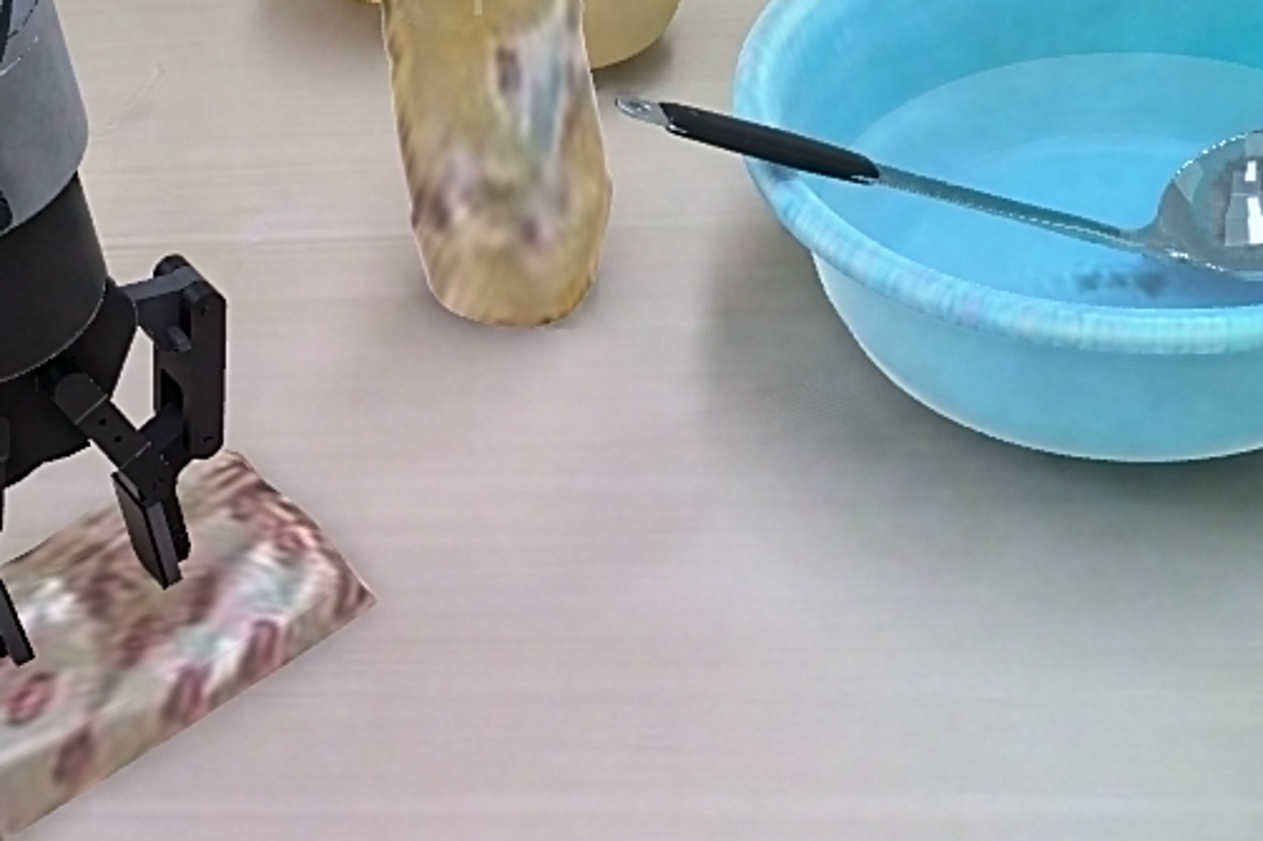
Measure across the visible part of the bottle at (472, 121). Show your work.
True size ≈ 7.1 cm
Endpoints: (396, 133), (597, 103)
Size in the image = √((597 - 396)² + (133 - 103)²) = 203 px
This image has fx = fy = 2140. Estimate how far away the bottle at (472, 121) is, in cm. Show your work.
Distance = focal length · true size / size in the image = 2140 · 7.1 / 203 = 74.8 cm
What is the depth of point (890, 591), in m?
0.667
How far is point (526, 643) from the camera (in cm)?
67.1
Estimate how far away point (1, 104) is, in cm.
51.5
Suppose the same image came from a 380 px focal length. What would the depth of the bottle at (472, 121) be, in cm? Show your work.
Distance = focal length · true size / size in the image = 380 · 7.1 / 203 = 13.3 cm
